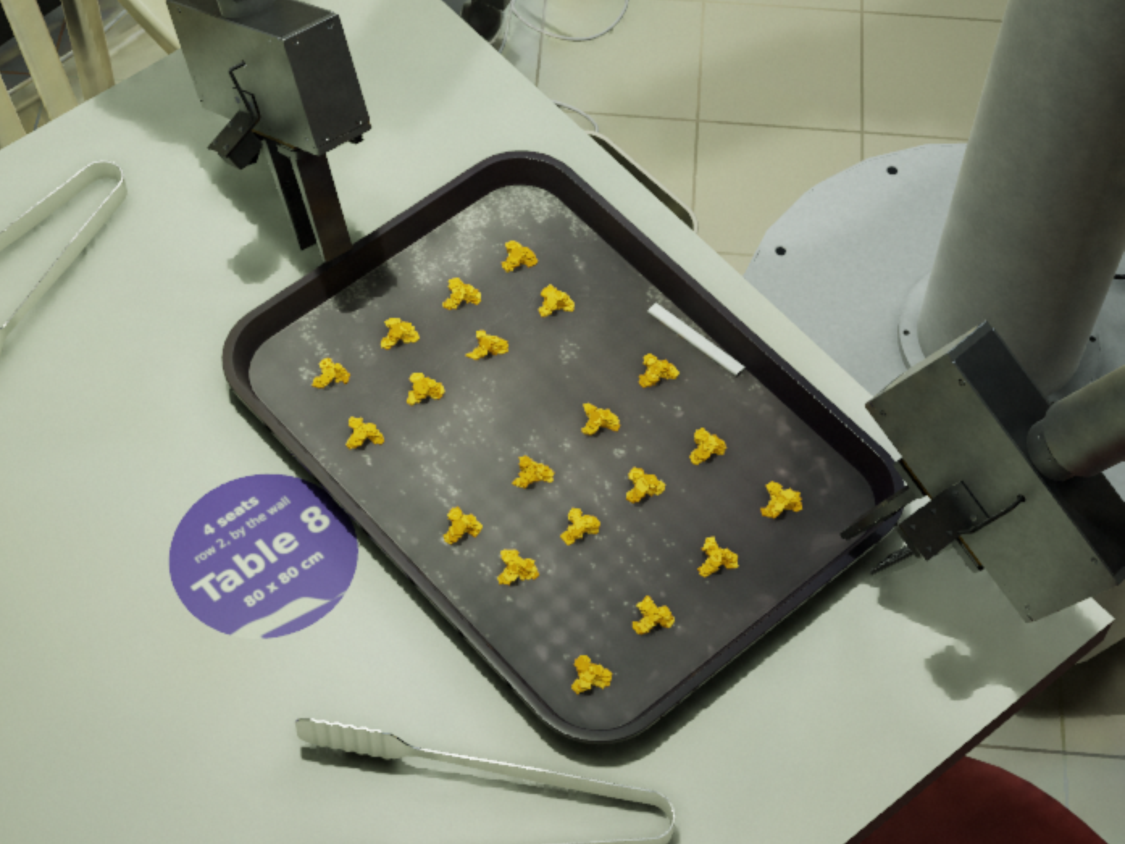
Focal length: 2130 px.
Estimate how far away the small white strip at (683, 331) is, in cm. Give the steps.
Physical span ≈ 8.2 cm
Edges: (650, 307), (741, 372)
Span in the image = √((741 - 650)² + (372 - 307)²) = 112 px
Distance from the camera = focal length · physical span / span in the image = 2130 · 8.2 / 112 = 155.9 cm
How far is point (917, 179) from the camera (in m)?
2.186
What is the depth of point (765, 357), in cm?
147.5
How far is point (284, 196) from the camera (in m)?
1.496
